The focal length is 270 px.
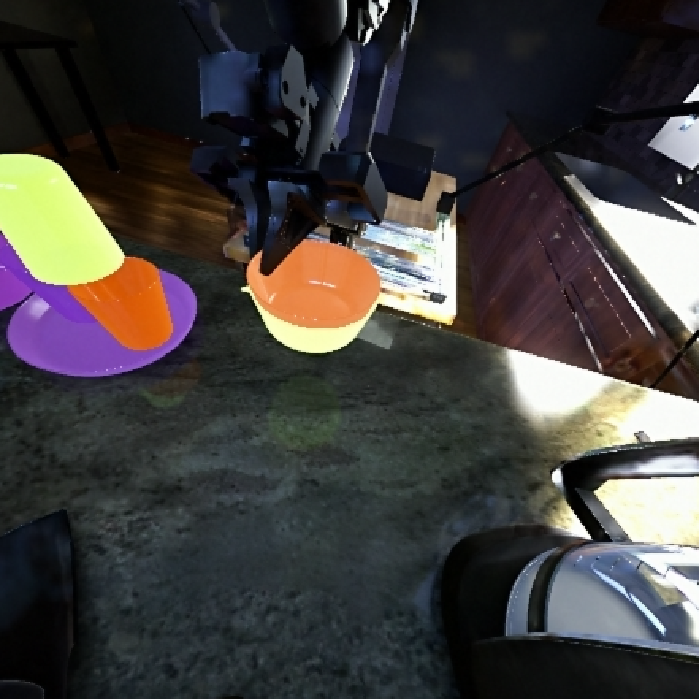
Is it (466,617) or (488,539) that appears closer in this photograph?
(466,617)

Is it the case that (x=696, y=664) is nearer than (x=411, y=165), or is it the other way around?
(x=696, y=664)

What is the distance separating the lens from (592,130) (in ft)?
2.077

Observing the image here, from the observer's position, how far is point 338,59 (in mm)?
242

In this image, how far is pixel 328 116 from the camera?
9.80 inches

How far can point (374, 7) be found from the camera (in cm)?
24.7

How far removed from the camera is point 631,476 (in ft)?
0.670

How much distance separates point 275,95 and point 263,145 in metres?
0.061

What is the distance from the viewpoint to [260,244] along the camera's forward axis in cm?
26.3

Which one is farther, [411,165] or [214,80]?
[411,165]

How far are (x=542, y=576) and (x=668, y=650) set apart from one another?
114 millimetres

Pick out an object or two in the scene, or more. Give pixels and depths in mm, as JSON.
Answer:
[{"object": "yellow cup", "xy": [76, 235], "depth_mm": 245}, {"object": "orange cup", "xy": [145, 328], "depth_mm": 298}, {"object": "orange bowl", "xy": [333, 292], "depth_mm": 311}, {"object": "yellow bowl", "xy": [289, 330], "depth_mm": 226}]

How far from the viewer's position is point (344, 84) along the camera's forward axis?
0.257 m

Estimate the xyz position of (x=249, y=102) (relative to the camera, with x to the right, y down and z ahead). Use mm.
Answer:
(-65, -156, 187)

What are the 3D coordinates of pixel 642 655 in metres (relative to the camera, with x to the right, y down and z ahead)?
(0.101, 0.107, 0.088)

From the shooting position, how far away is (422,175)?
1.018m

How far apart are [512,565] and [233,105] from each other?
0.405 metres

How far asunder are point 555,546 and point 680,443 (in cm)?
13.8
